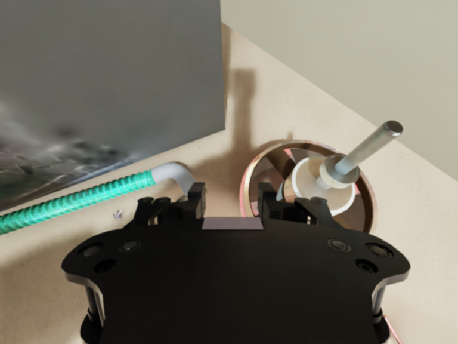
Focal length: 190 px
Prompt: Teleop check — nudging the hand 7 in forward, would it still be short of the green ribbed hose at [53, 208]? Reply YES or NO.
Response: NO

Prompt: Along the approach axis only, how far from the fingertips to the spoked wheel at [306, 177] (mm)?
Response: Approx. 52 mm.

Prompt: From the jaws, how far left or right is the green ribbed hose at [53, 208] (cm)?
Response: 23.2 cm to the left, roughly.

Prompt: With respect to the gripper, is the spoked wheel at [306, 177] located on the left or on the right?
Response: That's right.

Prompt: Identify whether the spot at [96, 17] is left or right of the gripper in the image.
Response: Confirmed: left.

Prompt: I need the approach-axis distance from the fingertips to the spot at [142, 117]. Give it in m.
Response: 0.132 m from the fingertips.

